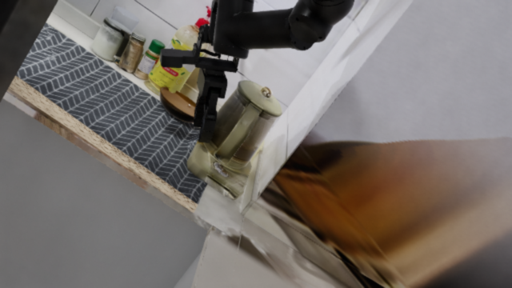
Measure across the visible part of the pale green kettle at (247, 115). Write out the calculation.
True size ≈ 21.2 cm
Edge pixels: (217, 159), (267, 87)
Size in pixels = √((267 - 217)² + (159 - 87)²) = 88 px
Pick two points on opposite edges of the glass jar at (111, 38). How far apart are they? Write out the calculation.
True size ≈ 8.7 cm
Edge pixels: (103, 57), (117, 28)
Size in pixels = √((117 - 103)² + (57 - 28)²) = 32 px
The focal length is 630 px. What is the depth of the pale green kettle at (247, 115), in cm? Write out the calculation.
Depth = focal length × true size / size in pixels = 630 × 21.2 / 88 = 151.8 cm
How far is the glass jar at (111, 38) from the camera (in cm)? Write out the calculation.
Depth = focal length × true size / size in pixels = 630 × 8.7 / 32 = 171.3 cm
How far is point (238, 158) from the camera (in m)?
1.482
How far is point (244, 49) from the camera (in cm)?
128.8
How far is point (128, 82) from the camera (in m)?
1.609
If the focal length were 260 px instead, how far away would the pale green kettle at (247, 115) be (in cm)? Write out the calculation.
Depth = focal length × true size / size in pixels = 260 × 21.2 / 88 = 62.6 cm
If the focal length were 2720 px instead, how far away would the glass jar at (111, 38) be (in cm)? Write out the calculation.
Depth = focal length × true size / size in pixels = 2720 × 8.7 / 32 = 739.5 cm
